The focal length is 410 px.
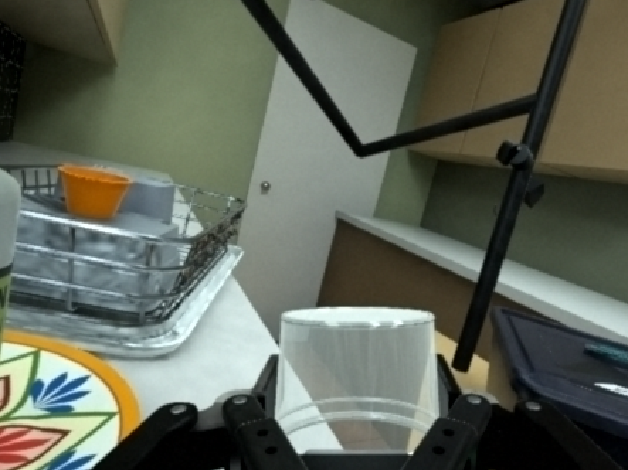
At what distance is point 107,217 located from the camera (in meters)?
0.510

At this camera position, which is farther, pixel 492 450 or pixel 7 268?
pixel 7 268

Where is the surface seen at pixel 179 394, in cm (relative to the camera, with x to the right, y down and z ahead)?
(-11.5, 13.9, 37.0)

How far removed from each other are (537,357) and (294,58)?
57.1cm

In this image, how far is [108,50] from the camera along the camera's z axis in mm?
1569

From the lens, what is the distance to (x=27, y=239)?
1.487 feet

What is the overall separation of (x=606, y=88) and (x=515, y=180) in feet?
4.692

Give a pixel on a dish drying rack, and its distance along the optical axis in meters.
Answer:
[158, 339], 0.443 meters

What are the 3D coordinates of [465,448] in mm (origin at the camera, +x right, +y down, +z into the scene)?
(41, 57, 105)

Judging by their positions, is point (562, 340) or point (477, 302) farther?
point (562, 340)

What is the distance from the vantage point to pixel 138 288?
461mm

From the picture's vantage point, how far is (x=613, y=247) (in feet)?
5.460

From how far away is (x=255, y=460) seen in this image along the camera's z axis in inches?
4.12

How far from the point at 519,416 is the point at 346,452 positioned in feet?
0.187

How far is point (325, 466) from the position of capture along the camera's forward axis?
0.359 ft

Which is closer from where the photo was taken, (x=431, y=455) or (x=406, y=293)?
(x=431, y=455)

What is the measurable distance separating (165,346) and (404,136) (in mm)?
475

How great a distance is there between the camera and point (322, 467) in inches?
4.29
